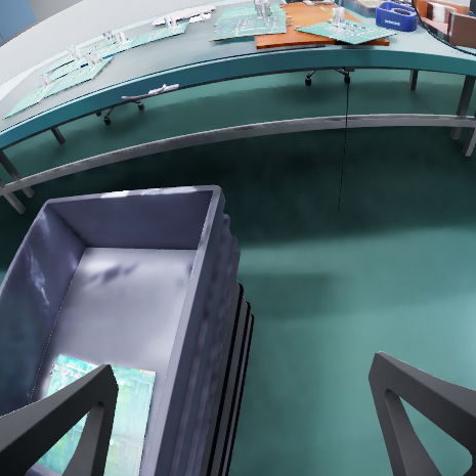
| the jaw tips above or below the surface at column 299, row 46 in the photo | Below. |
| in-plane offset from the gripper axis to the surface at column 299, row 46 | Right: 96 millimetres, up: 223 millimetres. |
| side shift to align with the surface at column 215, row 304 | Left: 29 millimetres. |
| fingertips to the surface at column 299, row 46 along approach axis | 360 millimetres. |
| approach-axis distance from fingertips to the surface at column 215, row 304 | 350 millimetres. |
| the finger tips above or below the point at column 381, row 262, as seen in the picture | Below. |
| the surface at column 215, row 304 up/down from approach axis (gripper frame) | Down: 185 millimetres. |
